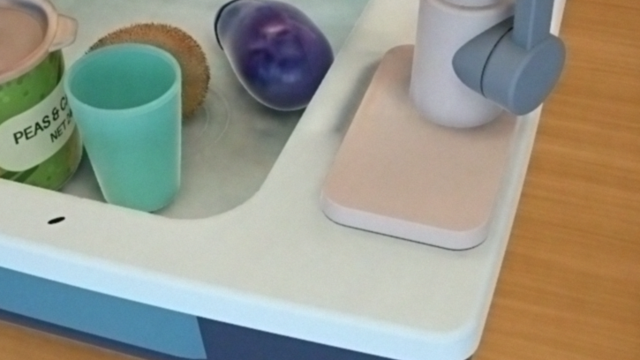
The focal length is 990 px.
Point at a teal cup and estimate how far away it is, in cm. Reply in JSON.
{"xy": [126, 144], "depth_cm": 34.2}
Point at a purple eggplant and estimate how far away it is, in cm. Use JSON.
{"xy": [269, 56], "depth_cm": 38.9}
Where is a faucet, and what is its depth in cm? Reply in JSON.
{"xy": [417, 185], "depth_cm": 28.7}
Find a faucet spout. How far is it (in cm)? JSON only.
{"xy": [459, 56], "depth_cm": 28.8}
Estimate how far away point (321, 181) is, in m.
0.299
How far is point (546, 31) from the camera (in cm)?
27.6
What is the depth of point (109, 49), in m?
0.358
